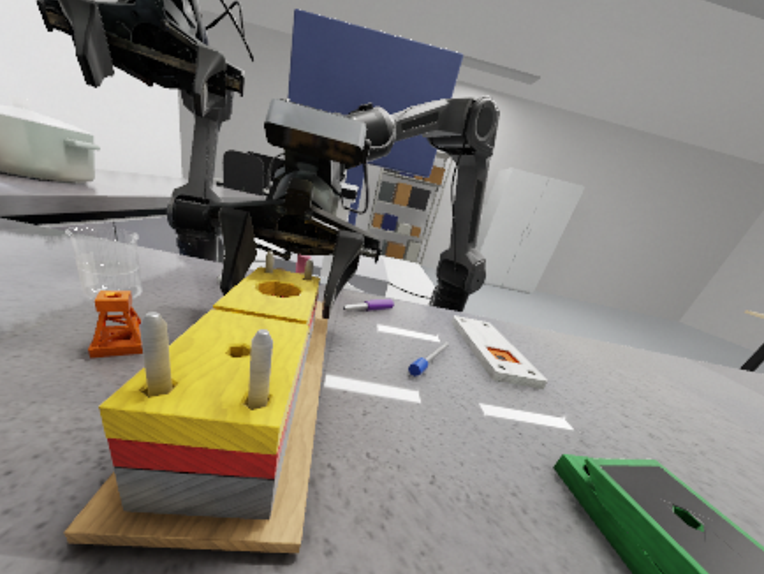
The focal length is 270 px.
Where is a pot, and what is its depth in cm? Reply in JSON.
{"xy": [4, 150], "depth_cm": 64.6}
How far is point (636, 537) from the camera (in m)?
0.134
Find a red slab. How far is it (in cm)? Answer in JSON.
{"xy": [136, 448], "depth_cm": 9.3}
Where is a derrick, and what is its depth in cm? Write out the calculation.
Location: (120, 345)
Opposite edges: (111, 290), (115, 355)
Span in the image = √((115 − 111)² + (355 − 290)²) = 65 px
Real span ≈ 4.6 cm
Depth = focal length × real span / span in the image = 270 × 4.6 / 65 = 19.1 cm
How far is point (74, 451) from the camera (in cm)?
13.1
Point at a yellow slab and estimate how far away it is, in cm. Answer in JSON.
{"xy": [213, 404], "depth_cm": 9.5}
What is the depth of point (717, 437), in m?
0.267
